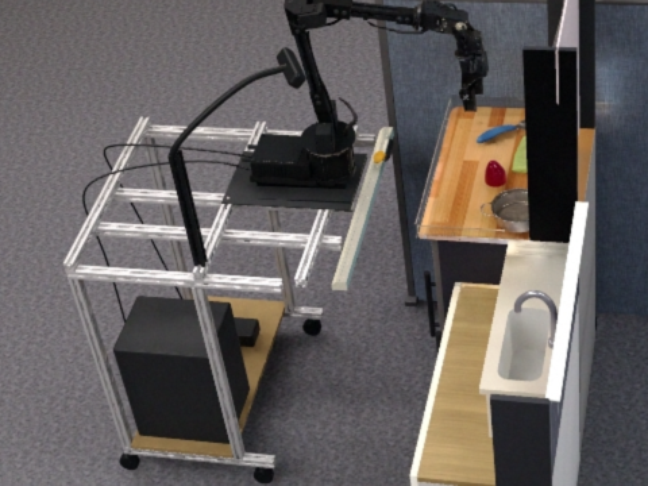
[request] Find the distance between the dark grey door at (439, 277) and the spot at (132, 228).
(A) 0.32 m
(B) 0.17 m
(C) 0.60 m
(D) 1.13 m
[reply] (C)
[request] Can you tell me which is farther away, the dark grey door at (439, 277) or the spot at (353, 27)?
(A) the dark grey door at (439, 277)
(B) the spot at (353, 27)
[reply] (B)
[request] Which has the larger distance to the camera, the spot at (132, 228) or the spot at (66, 174)?
(A) the spot at (66, 174)
(B) the spot at (132, 228)
[reply] (A)
[request] The spot at (610, 378) closer than the spot at (249, 285)?
(A) No
(B) Yes
[reply] (A)
[request] Distance of the spot at (209, 327) from the lens?
(A) 2.73 m
(B) 0.53 m
(C) 1.58 m
(D) 0.91 m
[reply] (A)
[request] camera to the spot at (266, 316) distance pls
(A) 5.43 m
(B) 1.19 m
(C) 1.98 m
(D) 3.28 m
[reply] (D)
[request] Any idea how far the spot at (266, 316) is from the spot at (66, 174)?
(A) 0.93 m
(B) 1.57 m
[reply] (A)
